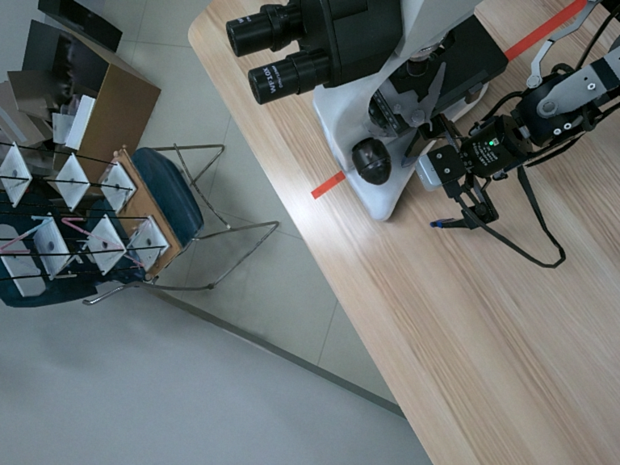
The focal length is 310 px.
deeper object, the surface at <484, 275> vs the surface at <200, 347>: surface at <200, 347>
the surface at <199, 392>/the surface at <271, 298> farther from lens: surface at <271, 298>
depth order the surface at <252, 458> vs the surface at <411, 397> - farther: surface at <252, 458>
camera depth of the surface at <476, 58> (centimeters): 36
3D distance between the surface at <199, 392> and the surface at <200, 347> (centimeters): 29
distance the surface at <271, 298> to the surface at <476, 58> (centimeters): 126
